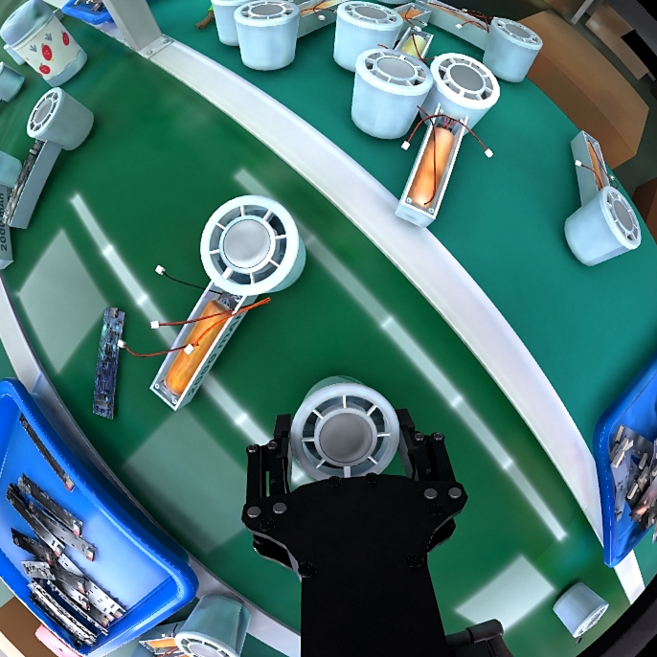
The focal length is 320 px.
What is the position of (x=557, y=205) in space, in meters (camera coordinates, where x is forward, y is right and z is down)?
(0.236, 0.224, -0.118)

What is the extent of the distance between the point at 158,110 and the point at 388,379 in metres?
0.34

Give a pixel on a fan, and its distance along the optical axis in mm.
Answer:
(508, 36), 179 mm

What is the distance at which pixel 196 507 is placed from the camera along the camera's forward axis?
0.728 feet

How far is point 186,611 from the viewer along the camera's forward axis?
0.691ft

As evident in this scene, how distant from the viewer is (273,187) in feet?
0.77

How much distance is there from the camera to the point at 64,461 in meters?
0.17

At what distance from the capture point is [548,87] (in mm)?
582

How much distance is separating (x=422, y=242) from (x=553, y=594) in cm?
45.4

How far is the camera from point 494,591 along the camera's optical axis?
226 mm

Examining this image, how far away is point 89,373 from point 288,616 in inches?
11.80

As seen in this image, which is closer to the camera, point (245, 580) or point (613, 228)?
point (613, 228)

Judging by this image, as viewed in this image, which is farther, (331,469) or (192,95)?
(192,95)

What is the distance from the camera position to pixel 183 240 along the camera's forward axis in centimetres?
23.0

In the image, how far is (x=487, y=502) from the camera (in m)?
0.23

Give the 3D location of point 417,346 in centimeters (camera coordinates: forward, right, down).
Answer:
(23.2, 6.7, 1.3)

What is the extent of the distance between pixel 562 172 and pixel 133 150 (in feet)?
1.41
